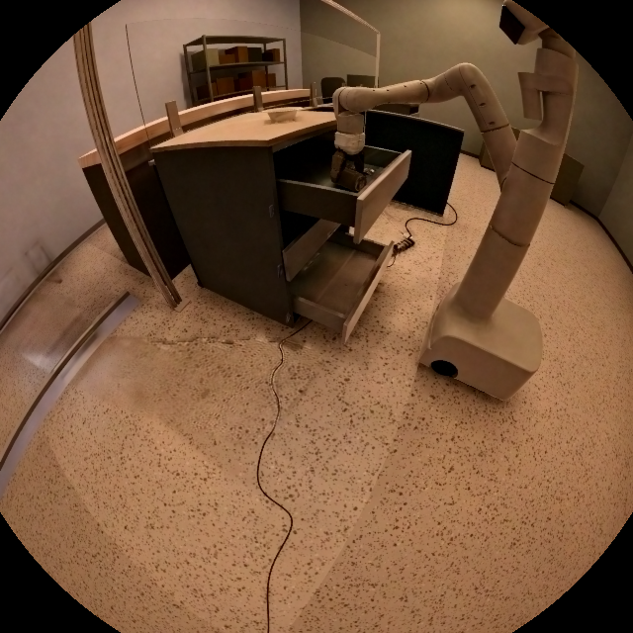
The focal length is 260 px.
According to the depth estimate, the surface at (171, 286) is 124.9 centimeters from the camera.
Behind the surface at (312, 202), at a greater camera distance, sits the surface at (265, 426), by 28.1 centimeters.
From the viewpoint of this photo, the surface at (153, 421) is 92.1 centimeters away.
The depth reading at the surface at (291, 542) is 65.2 centimeters.
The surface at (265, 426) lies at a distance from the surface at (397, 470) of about 53.9 centimeters.
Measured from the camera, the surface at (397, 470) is 81.3 centimeters away.
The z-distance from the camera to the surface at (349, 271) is 125.4 centimeters.
